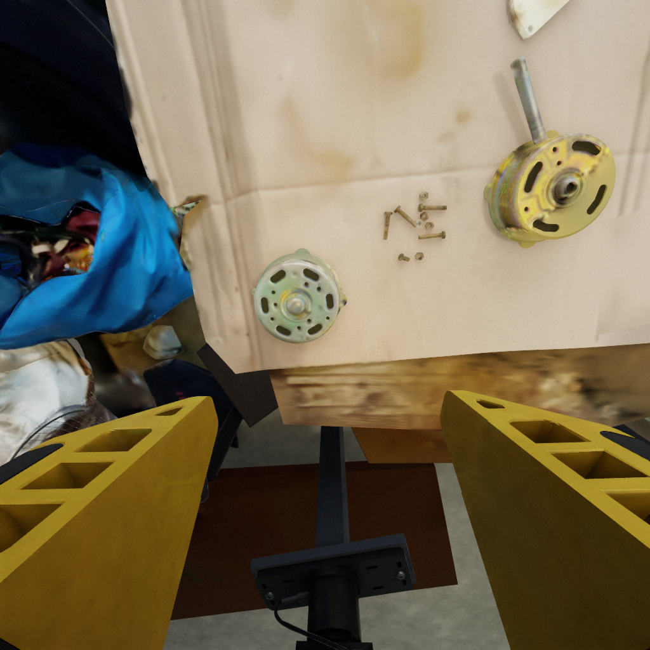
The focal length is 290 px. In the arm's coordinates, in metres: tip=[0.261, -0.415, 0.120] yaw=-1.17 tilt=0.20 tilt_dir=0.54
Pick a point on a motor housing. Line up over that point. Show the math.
Motor housing: pixel (287, 295)
Where the gripper would land: (329, 291)
Offset right in the image ≈ -0.036 m
Offset up in the image ≈ -0.003 m
Image right, in the arm's axes = (cos(yaw), sin(yaw)) = (cos(-1.17), sin(-1.17)) = (0.390, -0.921)
Image up, in the arm's axes = (-sin(yaw), cos(yaw)) = (0.921, 0.390)
Move = offset right * image right + offset up * image up = -0.036 * (0.390, -0.921) + (-0.003) * (0.921, 0.390) = (-0.017, 0.032) m
Target = tip + move = (0.261, -0.415) + (-0.017, 0.032) = (0.244, -0.383) m
Distance to move = sqrt((-0.017)^2 + 0.032^2) = 0.036 m
Lined up already (within 0.02 m)? 0.036 >= 0.02, so no
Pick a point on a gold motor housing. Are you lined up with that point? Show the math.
Gold motor housing: pixel (546, 205)
Where the gripper would land: (329, 291)
Offset right in the image ≈ 0.170 m
Offset up in the image ≈ 0.064 m
Image right, in the arm's axes = (cos(yaw), sin(yaw)) = (cos(-1.17), sin(-1.17)) = (0.390, -0.921)
Image up, in the arm's axes = (-sin(yaw), cos(yaw)) = (0.921, 0.390)
Move = offset right * image right + offset up * image up = 0.170 * (0.390, -0.921) + 0.064 * (0.921, 0.390) = (0.125, -0.132) m
Target = tip + move = (0.261, -0.415) + (0.125, -0.132) = (0.386, -0.547) m
Distance to move = sqrt(0.125^2 + (-0.132)^2) = 0.182 m
Lined up (within 0.02 m)? 0.182 >= 0.02, so no
